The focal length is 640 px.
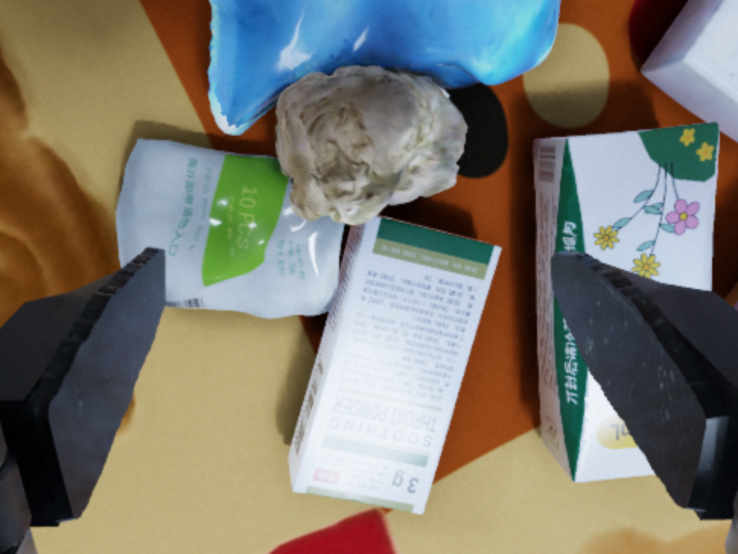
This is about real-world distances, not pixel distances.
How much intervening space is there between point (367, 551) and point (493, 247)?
0.487 feet

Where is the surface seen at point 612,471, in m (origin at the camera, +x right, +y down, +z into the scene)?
(0.087, 0.070, 0.236)

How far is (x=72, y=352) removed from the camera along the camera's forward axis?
8.1cm

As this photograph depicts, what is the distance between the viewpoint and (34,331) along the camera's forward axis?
8.6 centimetres

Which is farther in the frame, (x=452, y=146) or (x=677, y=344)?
(x=452, y=146)

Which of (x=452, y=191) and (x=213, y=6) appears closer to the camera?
(x=213, y=6)

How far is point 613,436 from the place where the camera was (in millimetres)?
232

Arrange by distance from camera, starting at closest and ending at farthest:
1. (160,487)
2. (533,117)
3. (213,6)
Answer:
(213,6), (533,117), (160,487)

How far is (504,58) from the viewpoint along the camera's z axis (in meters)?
0.211

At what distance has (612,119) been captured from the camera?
24.9cm

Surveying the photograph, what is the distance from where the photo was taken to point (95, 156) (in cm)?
24.0

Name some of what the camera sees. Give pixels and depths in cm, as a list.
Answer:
- crumpled brown paper (346, 142): 19.5 cm

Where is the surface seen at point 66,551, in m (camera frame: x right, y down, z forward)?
(-0.135, 0.122, 0.275)

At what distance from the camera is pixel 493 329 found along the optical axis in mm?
264

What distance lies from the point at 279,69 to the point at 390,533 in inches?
7.84

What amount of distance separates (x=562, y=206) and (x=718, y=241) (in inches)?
3.29

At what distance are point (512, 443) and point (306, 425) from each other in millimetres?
92

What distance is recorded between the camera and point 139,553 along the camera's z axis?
0.908 ft
